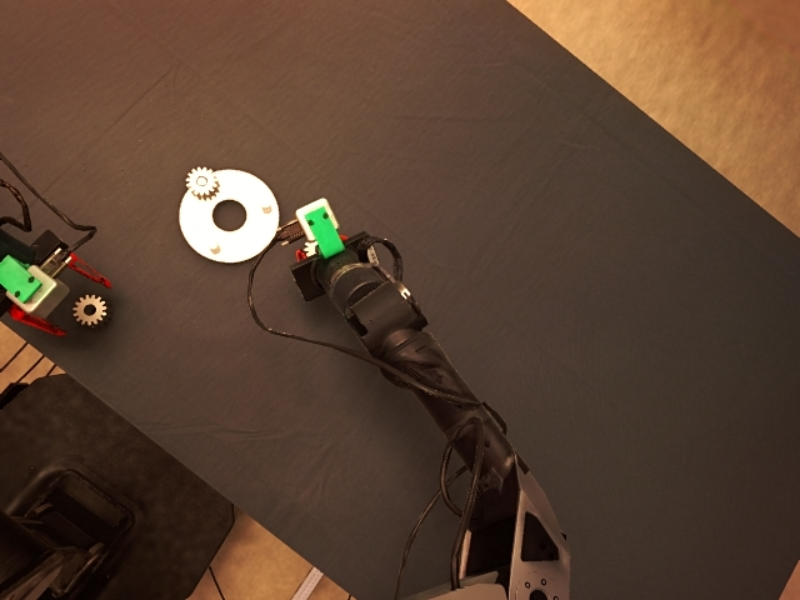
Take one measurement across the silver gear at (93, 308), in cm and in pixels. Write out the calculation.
Physical size ≈ 4.1 cm
Edge pixels: (87, 326), (99, 296)
Size in pixels = √((99 − 87)² + (326 − 296)²) = 32 px
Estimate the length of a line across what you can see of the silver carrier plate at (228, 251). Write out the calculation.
Physical size ≈ 13.5 cm
Edge pixels: (196, 250), (262, 183)
Size in pixels = √((262 − 196)² + (250 − 183)²) = 94 px
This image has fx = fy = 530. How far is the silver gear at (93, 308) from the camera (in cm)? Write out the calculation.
Depth = focal length × physical size ÷ size in pixels = 530 × 4.1 ÷ 32 = 67.9 cm
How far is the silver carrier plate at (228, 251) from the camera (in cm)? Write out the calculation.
Depth = focal length × physical size ÷ size in pixels = 530 × 13.5 ÷ 94 = 76.1 cm
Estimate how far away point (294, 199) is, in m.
0.800
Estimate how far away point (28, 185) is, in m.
0.529
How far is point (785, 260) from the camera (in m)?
0.913
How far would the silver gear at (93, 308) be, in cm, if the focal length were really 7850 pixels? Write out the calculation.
Depth = focal length × physical size ÷ size in pixels = 7850 × 4.1 ÷ 32 = 1005.8 cm
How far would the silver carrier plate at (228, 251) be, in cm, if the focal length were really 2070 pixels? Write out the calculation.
Depth = focal length × physical size ÷ size in pixels = 2070 × 13.5 ÷ 94 = 297.3 cm
